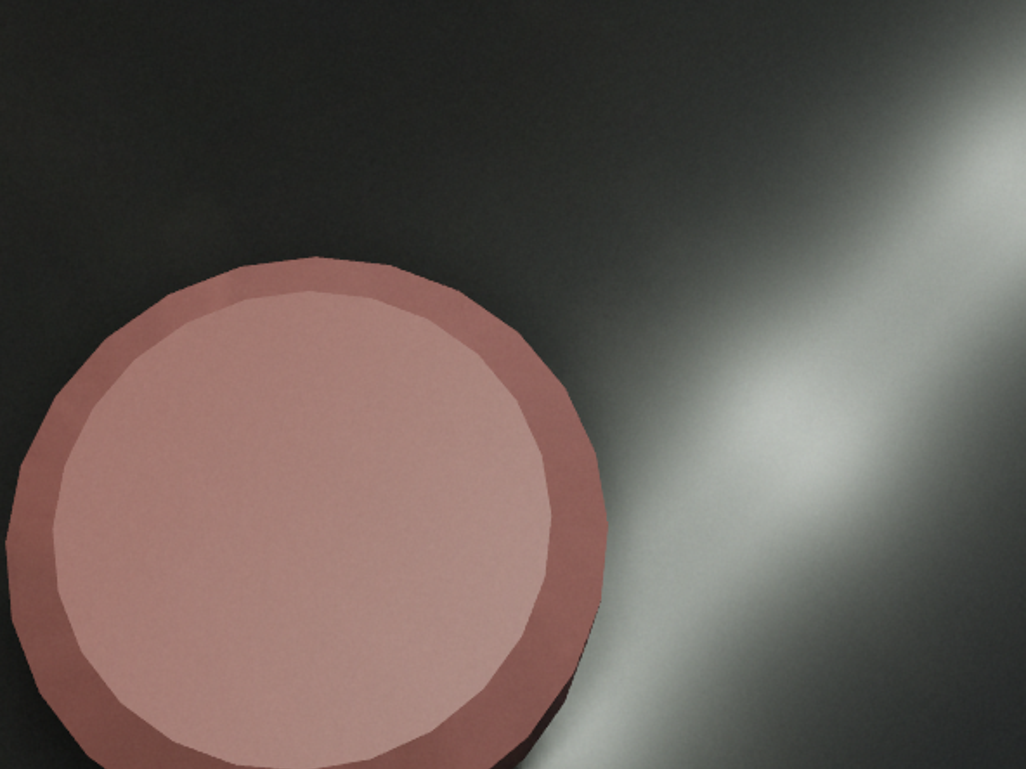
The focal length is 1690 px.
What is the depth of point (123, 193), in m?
0.18
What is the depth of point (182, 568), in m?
0.14
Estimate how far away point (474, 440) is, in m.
0.14
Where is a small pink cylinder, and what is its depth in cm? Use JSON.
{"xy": [243, 468], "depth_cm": 13.9}
